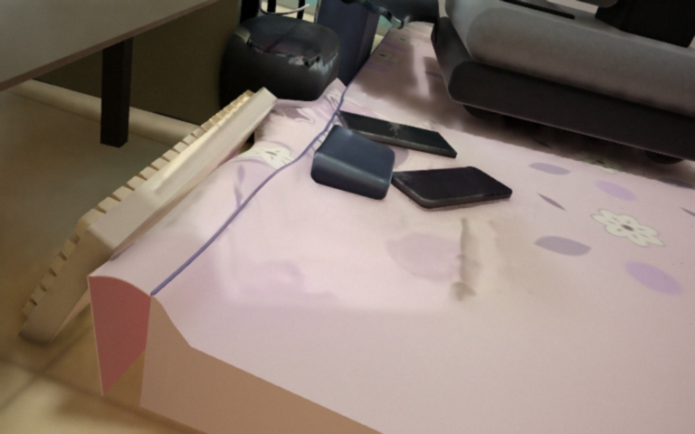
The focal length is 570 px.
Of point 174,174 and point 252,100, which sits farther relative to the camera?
point 252,100

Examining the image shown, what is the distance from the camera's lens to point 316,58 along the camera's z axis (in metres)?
0.773

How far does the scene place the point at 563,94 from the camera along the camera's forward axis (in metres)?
0.894

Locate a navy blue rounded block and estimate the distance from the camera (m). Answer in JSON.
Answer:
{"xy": [359, 156], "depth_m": 0.638}

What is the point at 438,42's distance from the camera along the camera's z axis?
1.149 meters

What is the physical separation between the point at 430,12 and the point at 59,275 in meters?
0.792

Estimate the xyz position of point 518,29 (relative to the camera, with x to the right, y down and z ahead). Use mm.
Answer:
(260, -284, 861)

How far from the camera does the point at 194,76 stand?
0.814 meters

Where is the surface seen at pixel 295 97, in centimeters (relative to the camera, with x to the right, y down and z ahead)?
(-7.0, -16.2, 76.7)

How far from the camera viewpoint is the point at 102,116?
0.707m

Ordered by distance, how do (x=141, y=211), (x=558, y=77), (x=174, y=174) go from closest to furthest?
(x=141, y=211)
(x=174, y=174)
(x=558, y=77)

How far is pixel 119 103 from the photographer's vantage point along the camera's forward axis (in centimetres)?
69.8

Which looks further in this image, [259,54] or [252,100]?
[259,54]

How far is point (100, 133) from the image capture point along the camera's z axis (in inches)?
28.29

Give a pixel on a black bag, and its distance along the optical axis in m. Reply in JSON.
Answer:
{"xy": [298, 62], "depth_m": 0.755}

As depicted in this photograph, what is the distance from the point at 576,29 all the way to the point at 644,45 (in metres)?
0.111

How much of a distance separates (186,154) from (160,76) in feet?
1.318

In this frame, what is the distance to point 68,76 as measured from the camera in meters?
0.843

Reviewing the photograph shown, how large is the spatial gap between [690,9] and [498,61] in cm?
37.8

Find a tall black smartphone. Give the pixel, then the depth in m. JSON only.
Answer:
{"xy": [435, 140], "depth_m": 0.820}
